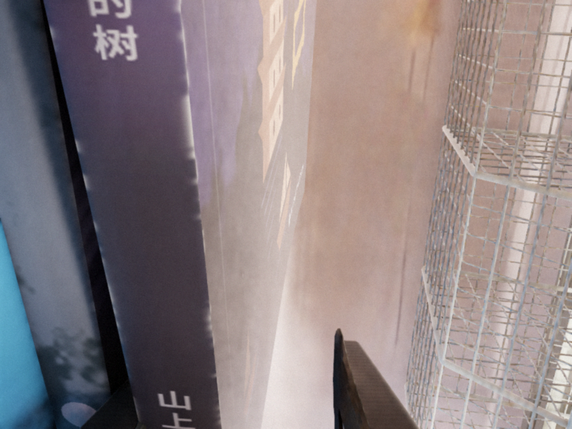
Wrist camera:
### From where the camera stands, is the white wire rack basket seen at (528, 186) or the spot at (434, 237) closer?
The white wire rack basket seen at (528, 186).

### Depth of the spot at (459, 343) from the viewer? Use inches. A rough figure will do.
11 inches.

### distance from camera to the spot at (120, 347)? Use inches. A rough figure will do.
3 inches.

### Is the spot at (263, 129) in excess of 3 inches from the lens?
Yes.

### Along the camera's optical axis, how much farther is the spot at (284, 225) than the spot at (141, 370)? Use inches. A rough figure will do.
3 inches.

